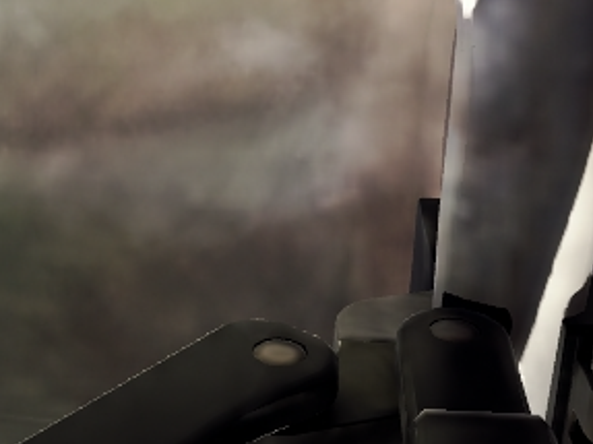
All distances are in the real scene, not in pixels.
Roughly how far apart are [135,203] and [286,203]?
2.6 centimetres

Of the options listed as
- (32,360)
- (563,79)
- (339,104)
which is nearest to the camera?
(563,79)

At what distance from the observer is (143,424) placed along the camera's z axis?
10.6 cm

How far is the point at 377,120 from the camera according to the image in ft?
0.643

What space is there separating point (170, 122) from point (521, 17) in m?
0.091

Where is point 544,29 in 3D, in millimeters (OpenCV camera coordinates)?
(25, -19, 122)

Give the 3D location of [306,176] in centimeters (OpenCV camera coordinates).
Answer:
(0.2, -0.8, 20.2)

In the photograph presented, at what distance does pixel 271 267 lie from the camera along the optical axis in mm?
210

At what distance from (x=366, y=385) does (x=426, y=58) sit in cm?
7.9

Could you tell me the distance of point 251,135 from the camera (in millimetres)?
201

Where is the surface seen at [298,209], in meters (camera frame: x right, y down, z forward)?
(0.000, -0.002, 0.205)

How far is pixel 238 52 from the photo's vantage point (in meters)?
0.195

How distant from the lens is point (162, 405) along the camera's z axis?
10.9 cm

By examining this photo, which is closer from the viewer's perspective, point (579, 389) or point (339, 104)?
point (579, 389)

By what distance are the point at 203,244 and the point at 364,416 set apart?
0.096m

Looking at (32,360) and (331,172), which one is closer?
(331,172)

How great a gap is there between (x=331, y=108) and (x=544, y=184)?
7.4 centimetres

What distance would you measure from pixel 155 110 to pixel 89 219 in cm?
2.4

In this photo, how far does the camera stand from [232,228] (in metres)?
0.208

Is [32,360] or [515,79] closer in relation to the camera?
[515,79]

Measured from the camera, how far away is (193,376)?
4.46 inches

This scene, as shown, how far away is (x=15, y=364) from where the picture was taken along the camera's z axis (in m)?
0.224

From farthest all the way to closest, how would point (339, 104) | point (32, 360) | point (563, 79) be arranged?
1. point (32, 360)
2. point (339, 104)
3. point (563, 79)
